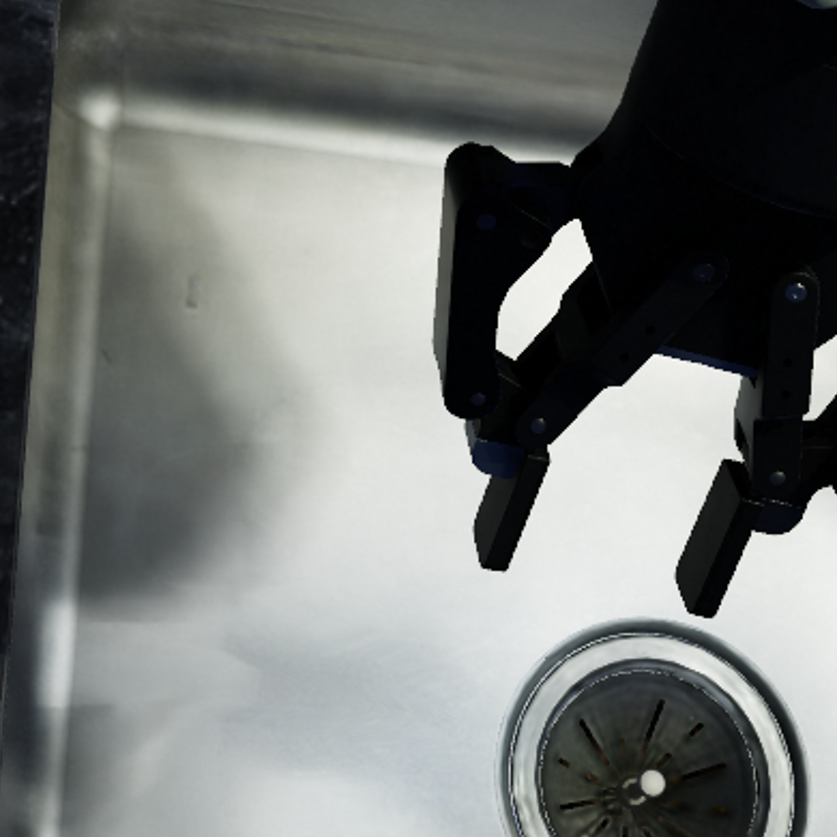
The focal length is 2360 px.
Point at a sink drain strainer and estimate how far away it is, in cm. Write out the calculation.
Pixel: (640, 833)
Edges: (539, 784), (757, 784)
Size in pixels = 757 - 539 = 218 px
Actual size ≈ 8.8 cm
Depth = focal length · actual size / size in pixels = 2360 · 8.8 / 218 = 95.3 cm
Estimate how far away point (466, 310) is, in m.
0.55
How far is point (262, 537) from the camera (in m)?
0.89
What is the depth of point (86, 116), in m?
0.90
